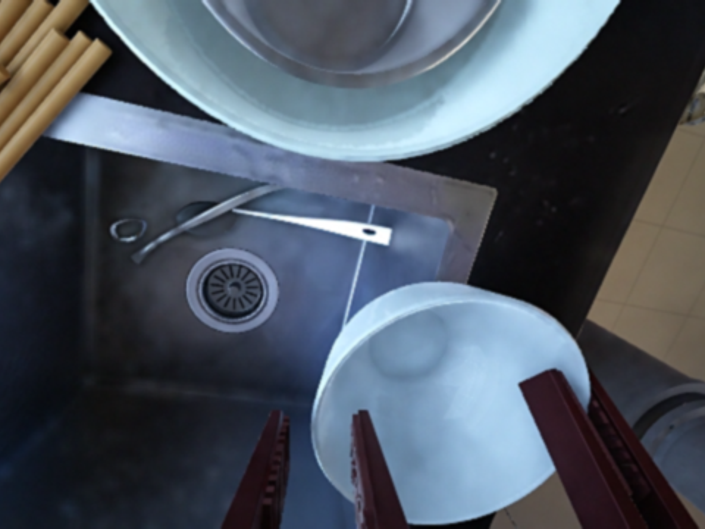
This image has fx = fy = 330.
Input: Say the depth of the wooden chopstick at (43,55). Give it in centimetres.
Output: 14.9
Input: Give me the direct distance from pixel (135,38) to the wooden chopstick at (43,55). Give it in centimetres.
Output: 11.6
Input: Can you tell me which is farther away, pixel (197,297) or pixel (135,38)?
Output: pixel (197,297)
Input: How far away from the viewer does pixel (702,506) sit, in centimetres?
Output: 39.7
Input: Estimate the distance that separates pixel (338,494) and pixel (197,297). Give it in centimetres.
Output: 27.0
Input: Could you estimate how far pixel (119,318) is from the camera, in centimetres?
Output: 38.7
Input: is pixel (3,443) further away than 50 cm from cam
(yes/no)
Output: No.
Input: How far from the camera would you say pixel (129,337) is, in centimetres?
Output: 39.6
